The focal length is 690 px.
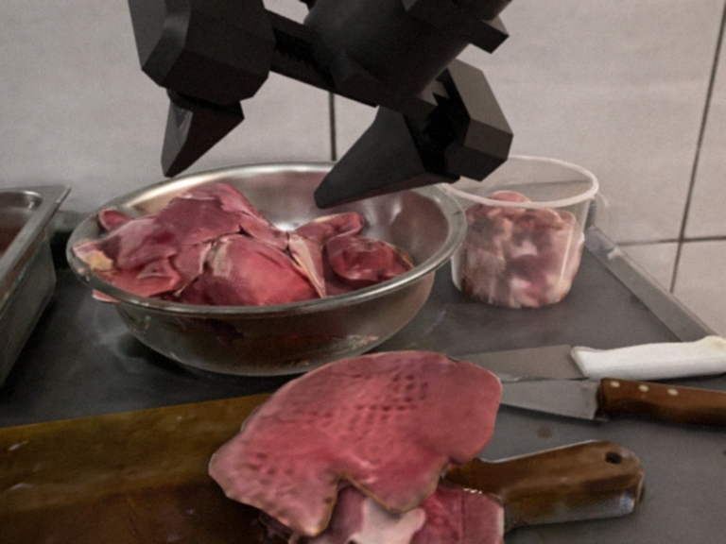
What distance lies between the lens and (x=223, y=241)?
0.537 meters

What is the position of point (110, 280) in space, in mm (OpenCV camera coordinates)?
(-189, 7, 517)

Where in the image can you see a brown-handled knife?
(662, 402)

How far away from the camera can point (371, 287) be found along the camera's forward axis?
0.483m

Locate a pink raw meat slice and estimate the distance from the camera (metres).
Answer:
(405,440), 0.396 metres

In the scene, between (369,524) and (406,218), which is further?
(406,218)

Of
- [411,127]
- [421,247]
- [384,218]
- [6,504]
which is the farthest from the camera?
[384,218]

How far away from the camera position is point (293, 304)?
0.464 m

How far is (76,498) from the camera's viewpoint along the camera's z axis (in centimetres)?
41.5

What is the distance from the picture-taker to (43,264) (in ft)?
2.179

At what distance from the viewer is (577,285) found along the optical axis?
27.43 inches

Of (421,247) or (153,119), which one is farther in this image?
(153,119)

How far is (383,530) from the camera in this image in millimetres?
366

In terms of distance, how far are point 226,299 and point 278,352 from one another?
59 millimetres

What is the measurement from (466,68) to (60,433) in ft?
1.163

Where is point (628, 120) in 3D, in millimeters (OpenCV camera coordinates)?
(306, -175, 799)

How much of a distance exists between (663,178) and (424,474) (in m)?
0.610

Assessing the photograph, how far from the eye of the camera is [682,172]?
83.7cm

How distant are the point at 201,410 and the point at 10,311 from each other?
210 mm
